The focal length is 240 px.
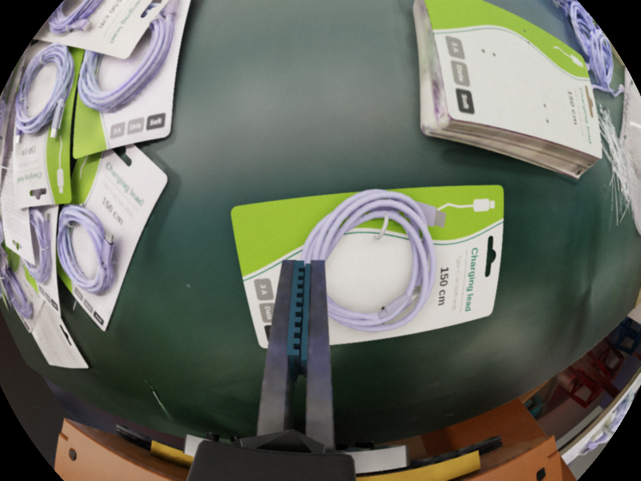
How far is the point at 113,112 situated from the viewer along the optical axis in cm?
11.1

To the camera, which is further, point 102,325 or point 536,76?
point 102,325

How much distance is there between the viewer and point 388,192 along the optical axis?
129 mm

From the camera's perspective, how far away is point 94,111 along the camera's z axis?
106mm

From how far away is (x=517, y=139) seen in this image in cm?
10.6

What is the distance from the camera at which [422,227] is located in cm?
12.8

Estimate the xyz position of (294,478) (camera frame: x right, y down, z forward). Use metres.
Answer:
(-0.003, 0.031, 0.020)

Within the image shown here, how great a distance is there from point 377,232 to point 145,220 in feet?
0.51

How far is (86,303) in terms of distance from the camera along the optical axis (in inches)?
6.08

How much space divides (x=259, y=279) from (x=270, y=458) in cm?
12.6

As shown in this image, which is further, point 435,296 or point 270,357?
point 435,296

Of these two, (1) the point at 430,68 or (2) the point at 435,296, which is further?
(2) the point at 435,296

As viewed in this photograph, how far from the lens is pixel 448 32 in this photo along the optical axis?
0.09 m

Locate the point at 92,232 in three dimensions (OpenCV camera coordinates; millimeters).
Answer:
(-173, -6, 127)

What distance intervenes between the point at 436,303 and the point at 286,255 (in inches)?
4.16

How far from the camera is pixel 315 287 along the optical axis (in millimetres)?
88

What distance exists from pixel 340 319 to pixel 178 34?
0.22m

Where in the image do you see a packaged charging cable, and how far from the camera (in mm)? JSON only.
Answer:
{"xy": [56, 175], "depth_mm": 110}
